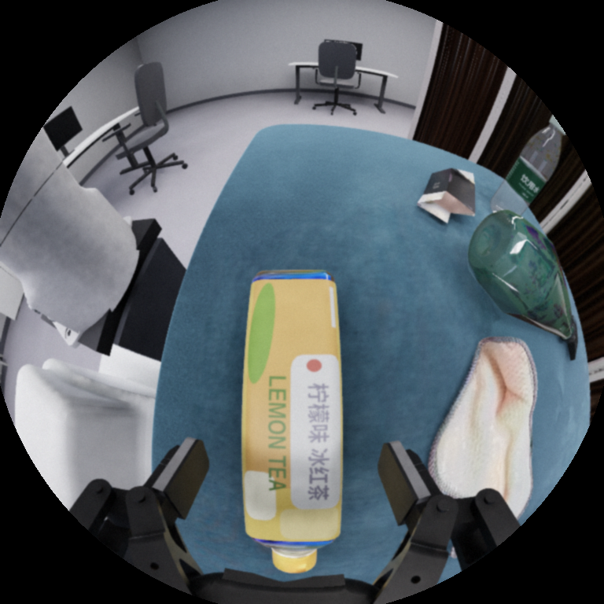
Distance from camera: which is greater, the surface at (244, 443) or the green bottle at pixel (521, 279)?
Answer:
My answer is the green bottle at pixel (521, 279).
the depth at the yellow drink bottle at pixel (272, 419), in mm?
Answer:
97 millimeters or so.
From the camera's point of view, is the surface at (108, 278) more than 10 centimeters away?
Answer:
Yes
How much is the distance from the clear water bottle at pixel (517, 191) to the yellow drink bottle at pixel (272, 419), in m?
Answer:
Just about 0.439 meters.
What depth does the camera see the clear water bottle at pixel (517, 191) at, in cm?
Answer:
About 18.6 centimeters.
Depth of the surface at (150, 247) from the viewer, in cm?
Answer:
Estimated at 21.5 centimeters.
